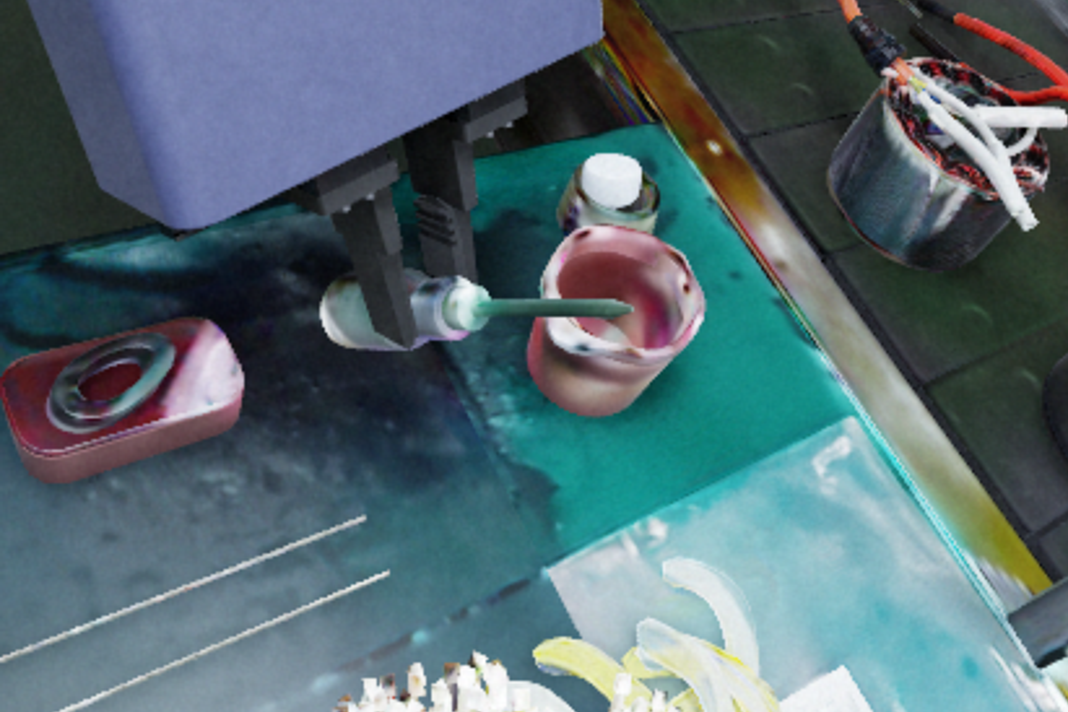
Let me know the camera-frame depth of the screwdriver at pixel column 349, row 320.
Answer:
about 340 mm
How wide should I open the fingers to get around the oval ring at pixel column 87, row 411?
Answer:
about 30 mm
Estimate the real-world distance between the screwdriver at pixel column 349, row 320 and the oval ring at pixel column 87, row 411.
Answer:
about 116 mm
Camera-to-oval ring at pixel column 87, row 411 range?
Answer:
about 371 mm
